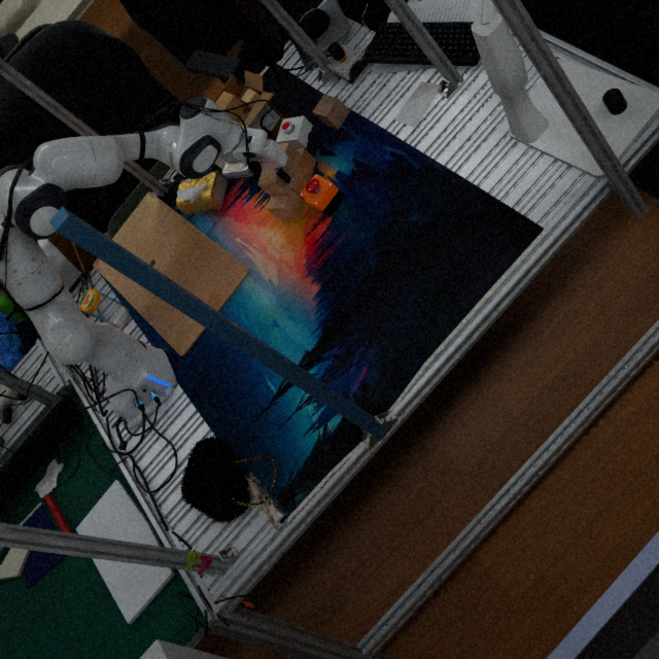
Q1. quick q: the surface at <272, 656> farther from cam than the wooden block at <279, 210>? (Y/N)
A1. Y.

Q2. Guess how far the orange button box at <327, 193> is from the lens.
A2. Approximately 236 cm.

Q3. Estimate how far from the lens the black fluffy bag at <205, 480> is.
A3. Approximately 218 cm.

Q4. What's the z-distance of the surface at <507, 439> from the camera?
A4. Approximately 278 cm.

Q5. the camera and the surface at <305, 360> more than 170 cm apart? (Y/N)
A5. Y.

